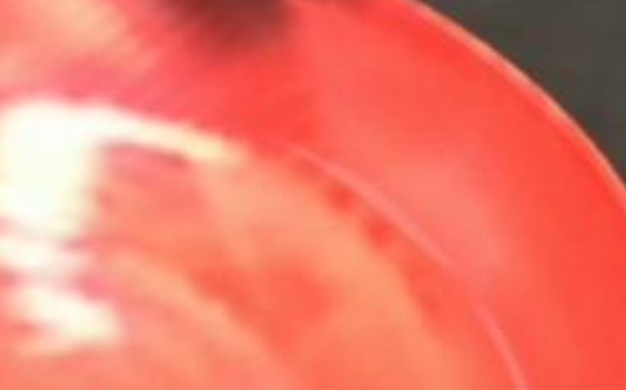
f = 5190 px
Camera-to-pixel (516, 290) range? ~60.0 centimetres
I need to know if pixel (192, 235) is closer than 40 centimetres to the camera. No
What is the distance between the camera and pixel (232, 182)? ~62.2 centimetres
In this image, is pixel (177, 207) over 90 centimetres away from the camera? No
